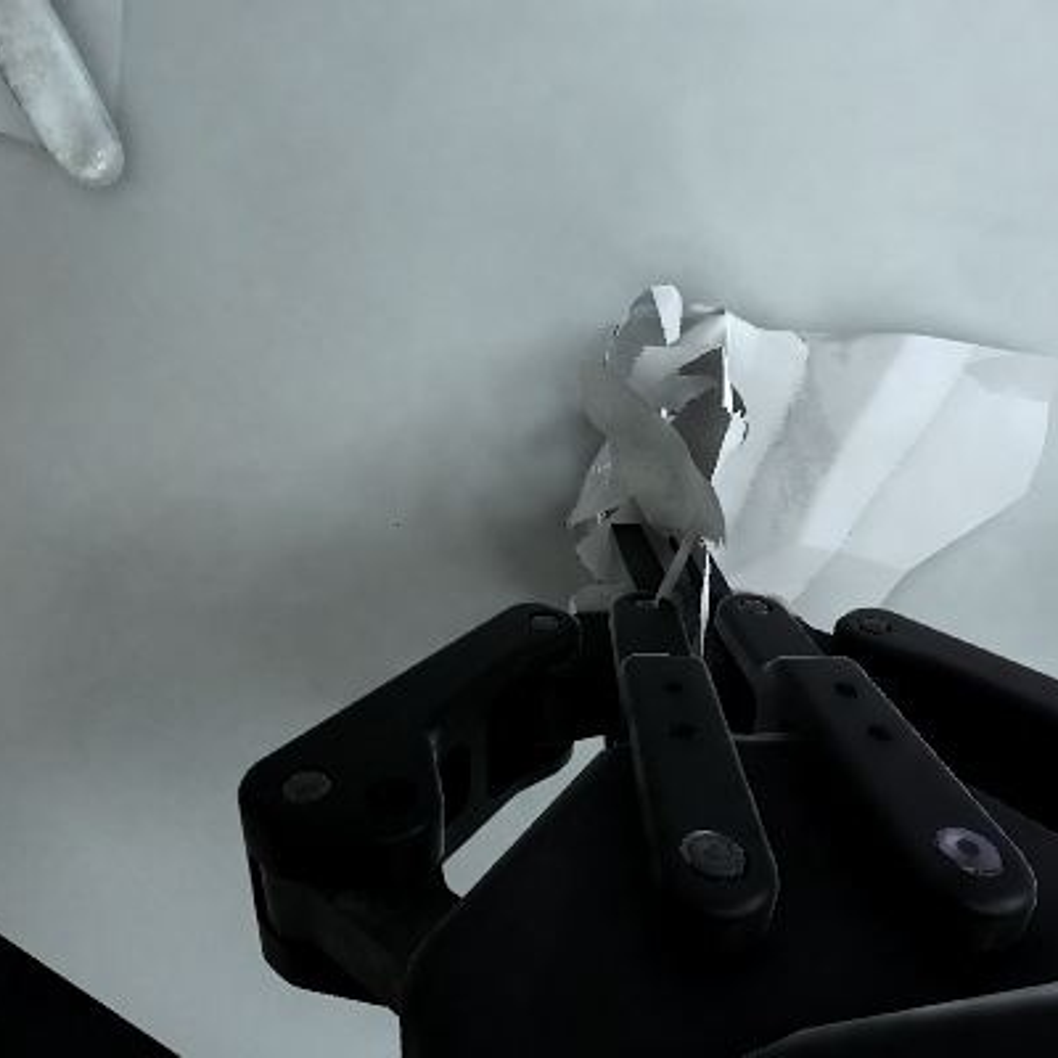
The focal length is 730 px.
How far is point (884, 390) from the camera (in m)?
0.189
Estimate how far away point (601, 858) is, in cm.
7.7
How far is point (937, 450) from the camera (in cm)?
19.6
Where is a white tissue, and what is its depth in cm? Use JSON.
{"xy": [837, 408], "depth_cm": 19.4}
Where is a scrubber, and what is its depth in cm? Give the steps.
Location: (72, 104)
Opposite edges: (16, 102), (84, 67)
Apparent span = sqrt((84 - 16)**2 + (102 - 67)**2) = 76 px
Real span ~ 2.4 cm
Depth = focal length * real span / apparent span = 730 * 2.4 / 76 = 23.1 cm
